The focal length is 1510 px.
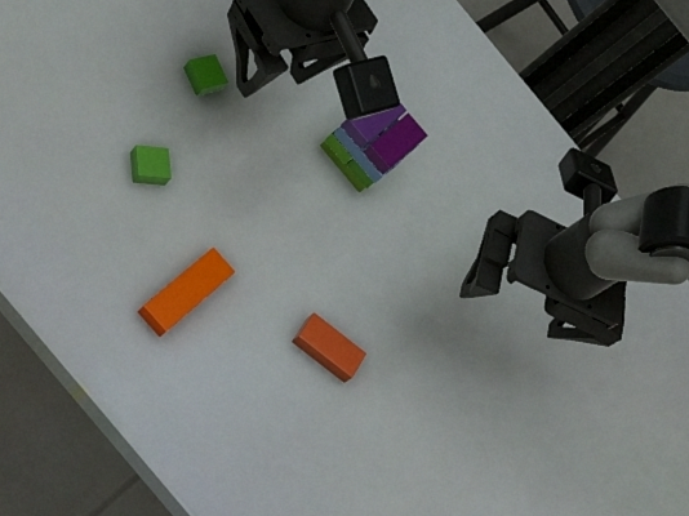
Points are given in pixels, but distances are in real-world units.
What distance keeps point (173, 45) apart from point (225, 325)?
26.0 centimetres

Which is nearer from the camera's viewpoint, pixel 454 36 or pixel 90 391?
pixel 90 391

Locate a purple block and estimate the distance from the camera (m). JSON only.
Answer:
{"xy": [387, 147], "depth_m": 1.314}

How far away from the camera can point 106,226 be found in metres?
1.23

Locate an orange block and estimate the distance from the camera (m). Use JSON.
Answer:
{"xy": [169, 301], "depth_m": 1.210}

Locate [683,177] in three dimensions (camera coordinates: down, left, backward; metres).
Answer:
(-0.141, -0.594, -2.636)

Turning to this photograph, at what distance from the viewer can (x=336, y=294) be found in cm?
130.6

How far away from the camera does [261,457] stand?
3.981ft

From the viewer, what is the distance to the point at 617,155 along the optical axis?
2581 mm

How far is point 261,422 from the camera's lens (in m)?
1.23

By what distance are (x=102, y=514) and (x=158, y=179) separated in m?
0.78

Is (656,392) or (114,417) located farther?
(656,392)

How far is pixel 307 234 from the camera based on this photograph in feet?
4.32

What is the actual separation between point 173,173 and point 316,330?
18.0cm

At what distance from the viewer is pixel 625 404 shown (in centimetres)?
141.0

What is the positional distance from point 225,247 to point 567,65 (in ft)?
2.07

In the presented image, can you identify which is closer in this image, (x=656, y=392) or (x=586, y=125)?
(x=656, y=392)

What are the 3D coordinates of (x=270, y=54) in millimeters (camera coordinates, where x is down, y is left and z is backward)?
(-160, 58, -1189)

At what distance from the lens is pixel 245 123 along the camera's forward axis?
1329 mm
